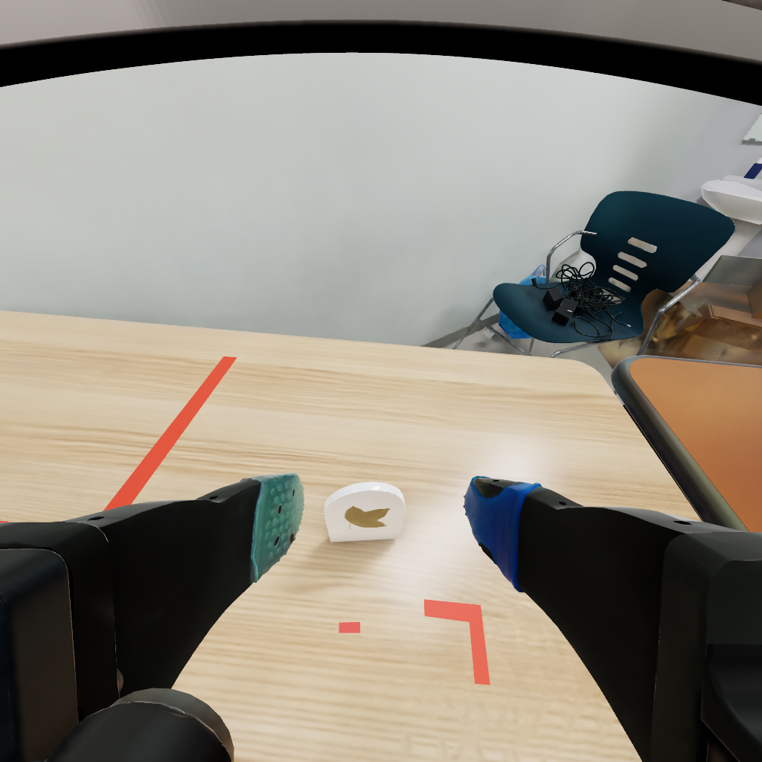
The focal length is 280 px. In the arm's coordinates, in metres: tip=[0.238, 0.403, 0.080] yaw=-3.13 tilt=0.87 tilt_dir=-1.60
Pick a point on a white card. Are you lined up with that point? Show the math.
White card: pixel (377, 521)
Spot straight below the gripper: (375, 572)
Offset right in the picture ~ 0.000 m
Offset up in the picture ~ 0.026 m
Picture right, in the arm's axes = (cos(yaw), sin(yaw)) = (cos(-3.13), sin(-3.13)) = (-1.000, -0.012)
Picture up, in the arm's axes = (-sin(yaw), cos(yaw)) = (0.012, -1.000)
Move = offset right * picture right + offset up * picture up = 0.000 * (-1.000, -0.012) + 0.026 * (0.012, -1.000) = (0.000, -0.026) m
Target = tip + move = (0.238, 0.403) + (0.000, -0.026) = (0.238, 0.377) m
Distance to move = sqrt(0.000**2 + (-0.026)**2) = 0.026 m
Lined up (within 0.02 m)? 0.026 >= 0.02, so no
